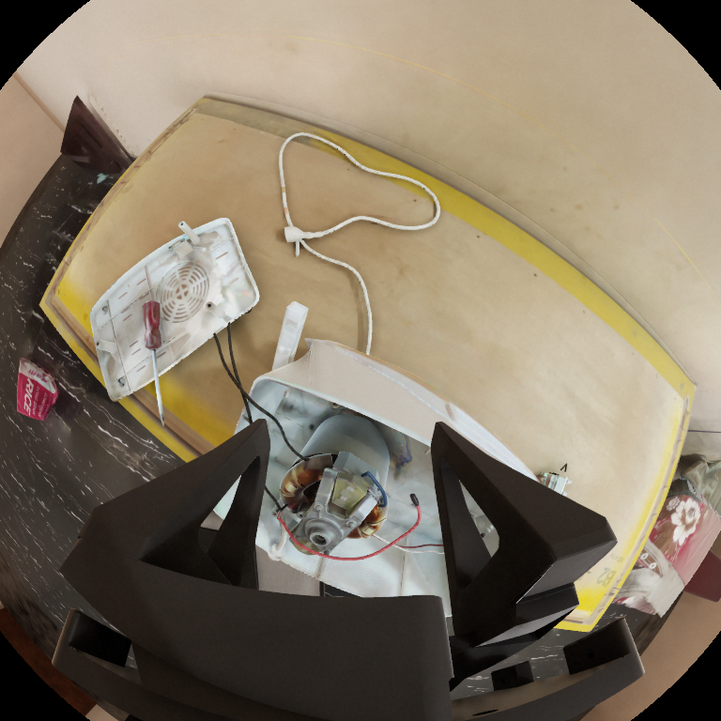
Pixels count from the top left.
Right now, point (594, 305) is four hundred eleven millimetres from the gripper tips.
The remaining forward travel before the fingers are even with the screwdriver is one hundred seventy millimetres.
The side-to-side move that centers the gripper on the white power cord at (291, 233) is seventy millimetres left.
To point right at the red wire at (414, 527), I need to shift thirty-seven millimetres right and eighty-eight millimetres down.
